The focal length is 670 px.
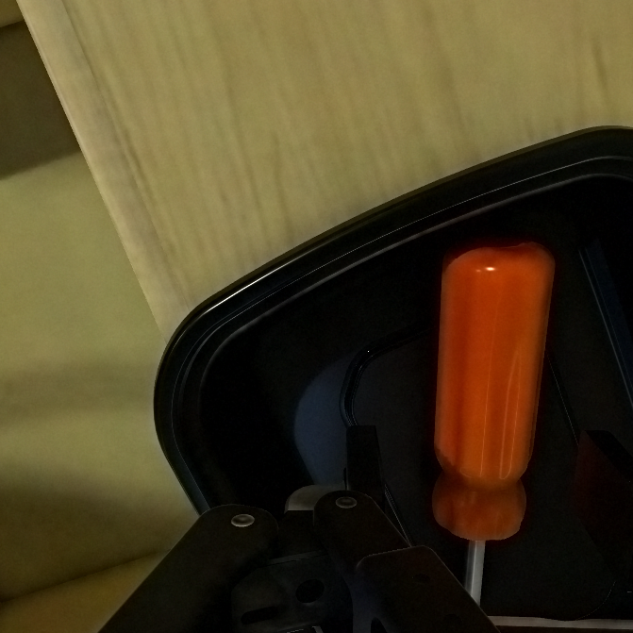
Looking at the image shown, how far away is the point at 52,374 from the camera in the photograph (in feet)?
1.30

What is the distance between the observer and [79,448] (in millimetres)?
409

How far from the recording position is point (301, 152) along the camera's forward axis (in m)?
0.19

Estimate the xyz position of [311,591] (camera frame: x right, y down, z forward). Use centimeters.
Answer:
(-0.1, 4.8, 11.4)

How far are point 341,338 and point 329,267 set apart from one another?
0.05 m

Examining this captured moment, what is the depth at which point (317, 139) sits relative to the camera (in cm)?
18.8

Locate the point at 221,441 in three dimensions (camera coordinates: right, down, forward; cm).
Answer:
(-2.5, 3.3, 17.7)

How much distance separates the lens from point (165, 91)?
0.601 ft

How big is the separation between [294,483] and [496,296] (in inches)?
3.52

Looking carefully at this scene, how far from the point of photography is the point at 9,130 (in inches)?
14.09

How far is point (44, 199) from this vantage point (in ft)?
1.21

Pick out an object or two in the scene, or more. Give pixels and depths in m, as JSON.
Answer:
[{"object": "orange screwdriver", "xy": [492, 271], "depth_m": 0.168}]

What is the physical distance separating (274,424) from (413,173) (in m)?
0.09

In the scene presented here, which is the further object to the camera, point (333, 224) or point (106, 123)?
point (106, 123)

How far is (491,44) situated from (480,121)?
0.77 inches

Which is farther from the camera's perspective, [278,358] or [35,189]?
[35,189]

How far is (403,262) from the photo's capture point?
19.8cm

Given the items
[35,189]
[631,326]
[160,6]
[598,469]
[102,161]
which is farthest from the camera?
[35,189]
